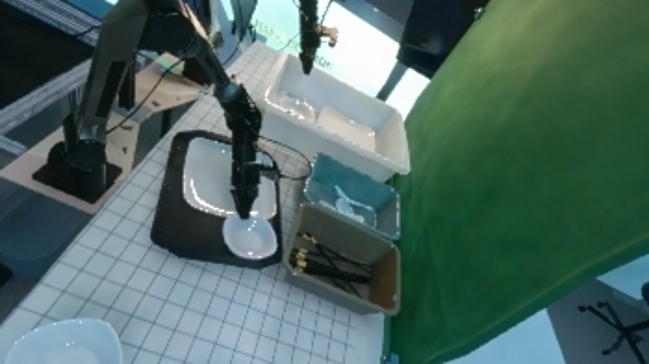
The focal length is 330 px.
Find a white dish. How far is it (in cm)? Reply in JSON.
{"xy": [253, 238], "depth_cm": 80.5}
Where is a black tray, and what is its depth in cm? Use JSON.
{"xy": [199, 227], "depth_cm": 76.3}
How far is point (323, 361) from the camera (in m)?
0.705
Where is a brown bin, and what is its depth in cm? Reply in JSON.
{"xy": [349, 242], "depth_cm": 89.0}
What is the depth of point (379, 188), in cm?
104.0
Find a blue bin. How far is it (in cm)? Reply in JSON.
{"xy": [318, 186], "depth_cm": 103.3}
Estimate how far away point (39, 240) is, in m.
1.132
